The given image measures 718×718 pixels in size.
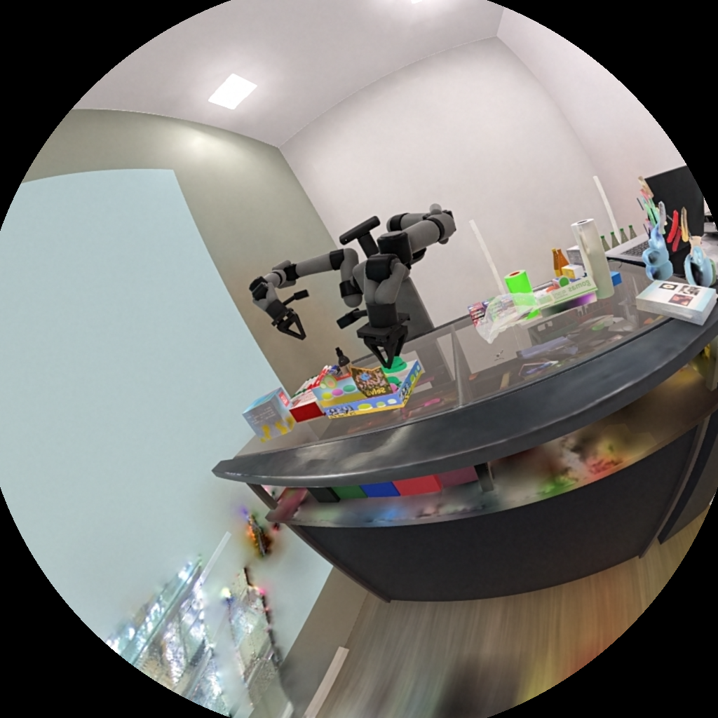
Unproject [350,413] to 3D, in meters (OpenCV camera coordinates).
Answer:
(-0.017, 0.112, 0.536)

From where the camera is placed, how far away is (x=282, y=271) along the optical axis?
1.009 metres

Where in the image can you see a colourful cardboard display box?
[332,388]

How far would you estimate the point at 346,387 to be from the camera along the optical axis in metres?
0.503

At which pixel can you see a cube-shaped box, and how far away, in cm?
(275, 407), 60.8 cm

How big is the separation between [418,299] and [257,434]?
74.0 centimetres

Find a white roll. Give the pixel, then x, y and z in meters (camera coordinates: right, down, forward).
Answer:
(598, 260), at (0.474, -0.195, 0.340)

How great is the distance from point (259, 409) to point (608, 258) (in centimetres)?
109.5

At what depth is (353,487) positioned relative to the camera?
1.806 ft

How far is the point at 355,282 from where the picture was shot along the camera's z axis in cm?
99.5

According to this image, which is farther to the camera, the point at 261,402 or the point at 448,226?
the point at 261,402

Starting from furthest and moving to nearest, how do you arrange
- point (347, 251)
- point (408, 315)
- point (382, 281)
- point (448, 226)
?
1. point (347, 251)
2. point (448, 226)
3. point (408, 315)
4. point (382, 281)

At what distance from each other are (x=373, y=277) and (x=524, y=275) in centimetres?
32.7

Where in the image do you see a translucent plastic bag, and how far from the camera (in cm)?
(498, 322), 43.3 cm

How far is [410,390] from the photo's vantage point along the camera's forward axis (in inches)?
19.35

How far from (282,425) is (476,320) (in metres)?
0.552

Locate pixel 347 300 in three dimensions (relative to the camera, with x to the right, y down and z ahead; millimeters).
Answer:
(-47, -237, 1044)

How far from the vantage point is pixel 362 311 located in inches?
20.34

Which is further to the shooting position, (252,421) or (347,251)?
(347,251)

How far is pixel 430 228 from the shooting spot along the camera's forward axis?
1.716 feet

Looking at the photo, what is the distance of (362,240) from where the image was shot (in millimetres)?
944
